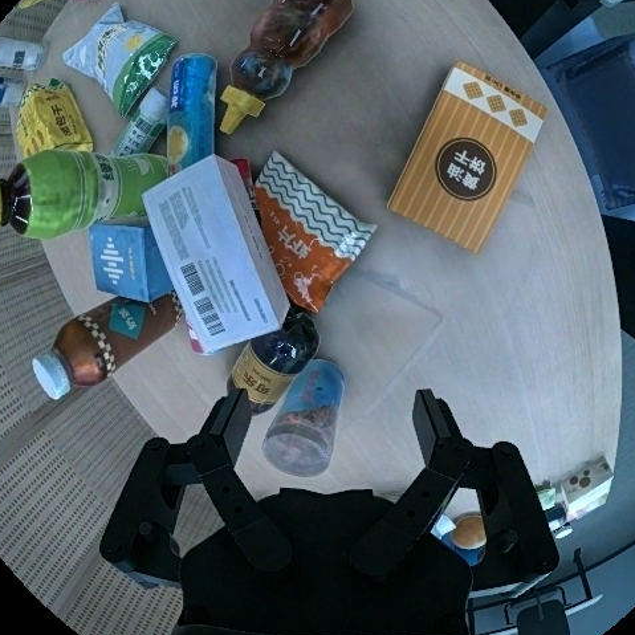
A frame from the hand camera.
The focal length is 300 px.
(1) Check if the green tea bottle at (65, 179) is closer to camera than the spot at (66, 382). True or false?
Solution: True.
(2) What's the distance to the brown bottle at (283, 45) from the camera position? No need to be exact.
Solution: About 16 centimeters.
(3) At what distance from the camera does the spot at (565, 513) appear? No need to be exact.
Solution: About 33 centimeters.
